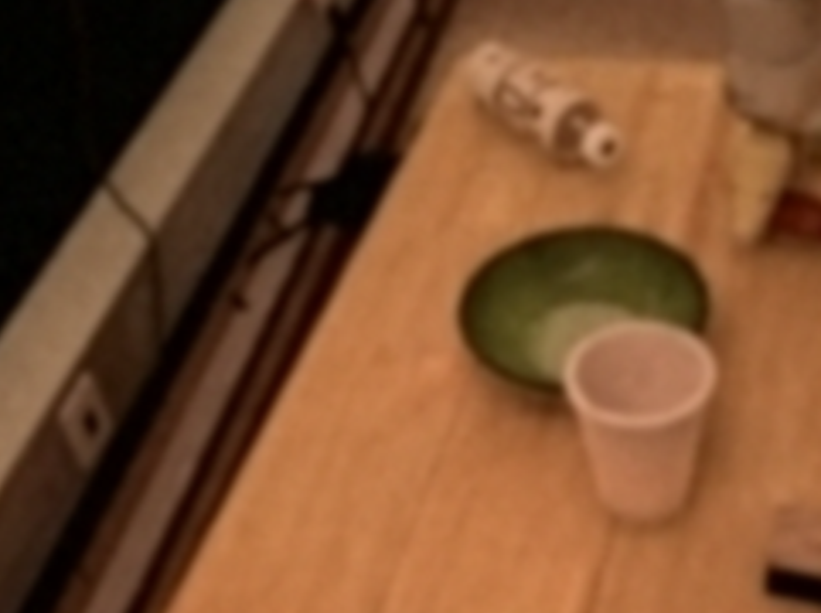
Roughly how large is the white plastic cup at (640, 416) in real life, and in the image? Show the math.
True size ≈ 14.6 cm
Edge pixels: (640, 323), (640, 524)
Apparent size = 524 - 323 = 201 px
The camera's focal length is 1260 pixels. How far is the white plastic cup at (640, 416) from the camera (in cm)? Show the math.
Depth = focal length * true size / apparent size = 1260 * 14.6 / 201 = 91.5 cm
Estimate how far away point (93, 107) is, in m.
1.440
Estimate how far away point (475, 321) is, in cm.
105.3
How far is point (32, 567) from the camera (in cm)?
113.6
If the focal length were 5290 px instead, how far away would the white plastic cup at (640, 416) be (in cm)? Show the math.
Depth = focal length * true size / apparent size = 5290 * 14.6 / 201 = 384.2 cm
